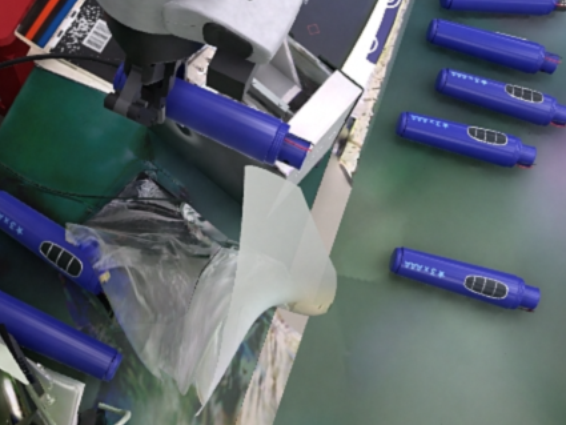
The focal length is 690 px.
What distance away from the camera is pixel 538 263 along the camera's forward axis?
82.9 centimetres

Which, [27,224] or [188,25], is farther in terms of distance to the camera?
[27,224]

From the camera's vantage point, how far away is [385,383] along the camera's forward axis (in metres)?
0.75

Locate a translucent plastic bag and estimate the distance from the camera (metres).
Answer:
[200, 345], 0.638 metres

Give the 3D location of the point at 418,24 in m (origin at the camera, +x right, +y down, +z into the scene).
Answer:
(0.179, -0.246, 0.907)

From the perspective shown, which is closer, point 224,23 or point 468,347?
point 224,23

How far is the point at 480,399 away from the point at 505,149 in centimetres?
29.2

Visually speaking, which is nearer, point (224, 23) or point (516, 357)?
point (224, 23)

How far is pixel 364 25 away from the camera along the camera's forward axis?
0.88 metres

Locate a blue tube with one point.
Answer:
(271, 135)

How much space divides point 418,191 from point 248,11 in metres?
0.48

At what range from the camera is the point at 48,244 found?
679 millimetres

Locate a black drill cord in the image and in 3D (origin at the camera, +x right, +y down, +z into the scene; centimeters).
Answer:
[117,61], at (-18.2, -16.6, 76.8)

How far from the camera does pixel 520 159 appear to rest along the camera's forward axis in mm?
836

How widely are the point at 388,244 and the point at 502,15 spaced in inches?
14.83

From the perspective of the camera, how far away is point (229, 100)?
22.73 inches

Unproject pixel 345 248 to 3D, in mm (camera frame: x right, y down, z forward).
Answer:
(72, 41, 791)

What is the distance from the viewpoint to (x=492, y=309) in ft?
2.62

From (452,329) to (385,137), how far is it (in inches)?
9.53

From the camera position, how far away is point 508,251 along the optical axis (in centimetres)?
82.6
